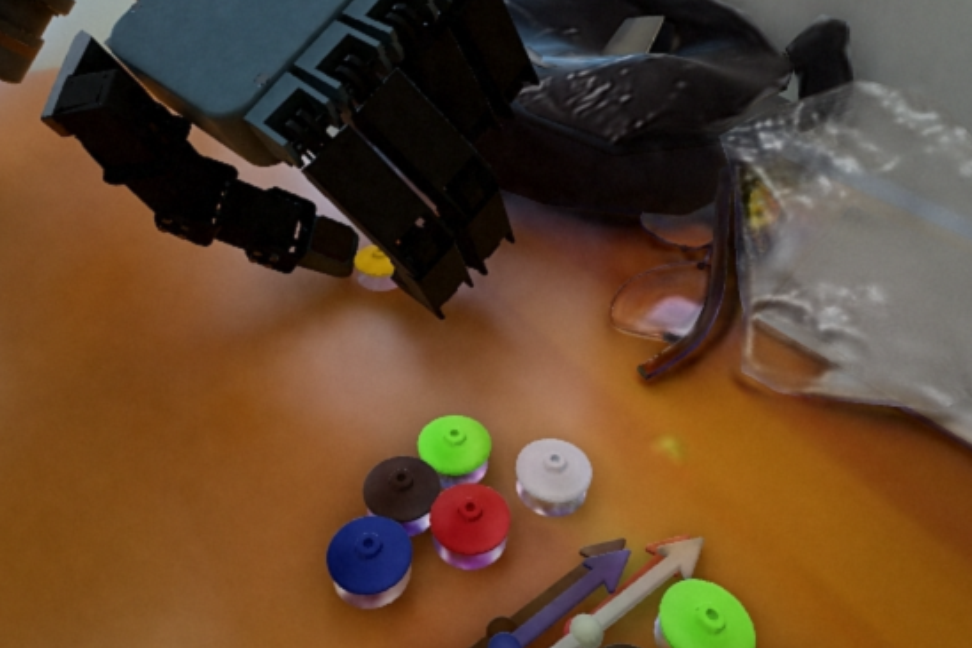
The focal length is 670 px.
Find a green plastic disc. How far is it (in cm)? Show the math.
Location: (444, 451)
Edges: (419, 451), (489, 451)
Apparent span = 489 - 419 = 70 px
True span ≈ 2.3 cm
Distance from the camera = focal length × true span / apparent span = 670 × 2.3 / 70 = 22.0 cm
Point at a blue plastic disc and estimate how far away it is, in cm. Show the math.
Location: (378, 547)
Edges: (369, 517), (369, 608)
Apparent span = 608 - 517 = 91 px
True span ≈ 2.5 cm
Distance from the camera = focal length × true span / apparent span = 670 × 2.5 / 91 = 18.4 cm
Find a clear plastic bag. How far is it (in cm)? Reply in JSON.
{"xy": [919, 240], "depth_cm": 29.2}
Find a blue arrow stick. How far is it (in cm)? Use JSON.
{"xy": [605, 570], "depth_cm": 19.5}
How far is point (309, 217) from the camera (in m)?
0.307
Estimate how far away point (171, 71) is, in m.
0.238
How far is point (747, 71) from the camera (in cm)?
36.3
